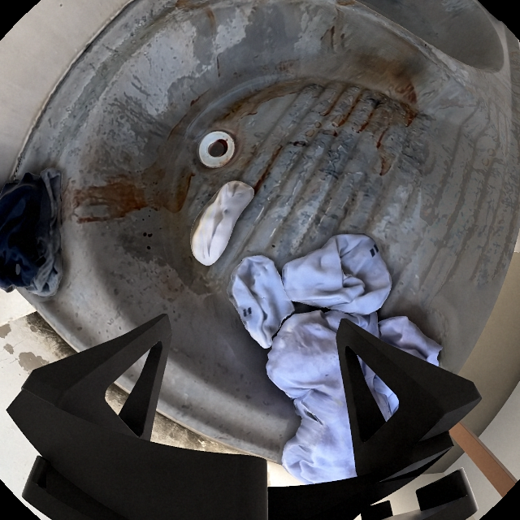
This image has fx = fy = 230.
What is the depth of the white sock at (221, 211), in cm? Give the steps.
True size ~ 11.7 cm
Edges: (196, 258), (239, 181)
Size in the image = sqrt((239 - 196)**2 + (258 - 181)**2) = 88 px
Distance = focal length * true size / size in the image = 230 * 11.7 / 88 = 30.6 cm
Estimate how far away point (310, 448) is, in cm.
17.0
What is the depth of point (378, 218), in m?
0.269
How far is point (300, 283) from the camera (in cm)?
27.0
